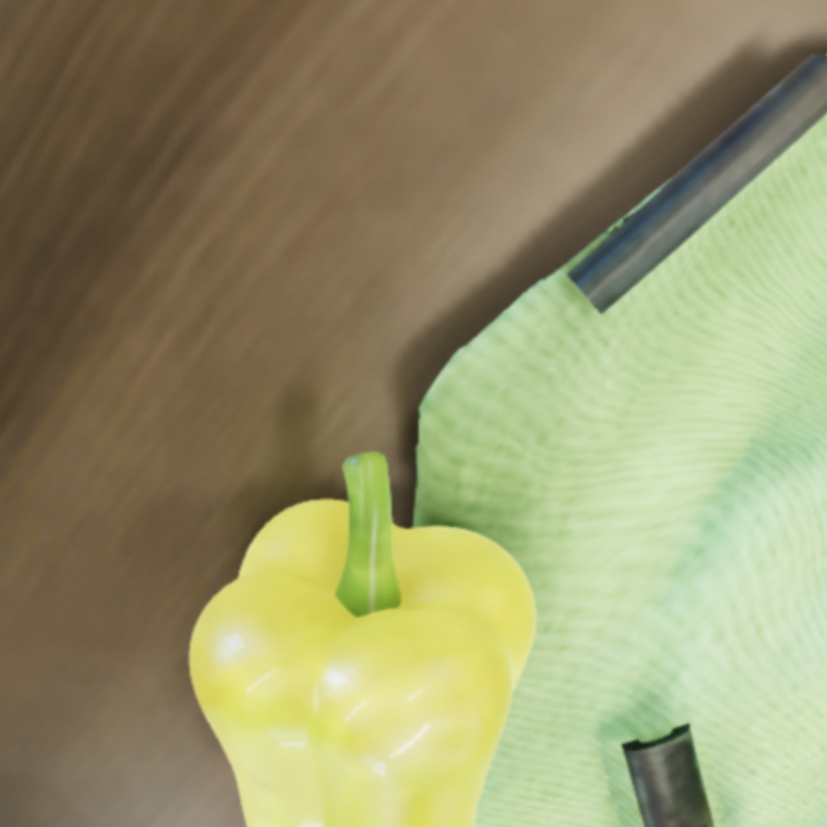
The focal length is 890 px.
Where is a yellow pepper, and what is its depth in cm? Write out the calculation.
Pixel: (316, 654)
Edges: (196, 621), (506, 719)
Span in pixels = sqrt((506 - 196)**2 + (719 - 621)**2) = 325 px
Actual span ~ 4.2 cm
Depth = focal length * actual span / span in pixels = 890 * 4.2 / 325 = 11.5 cm
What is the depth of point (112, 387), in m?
0.134
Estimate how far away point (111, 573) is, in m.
0.147
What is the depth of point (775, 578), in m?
0.141
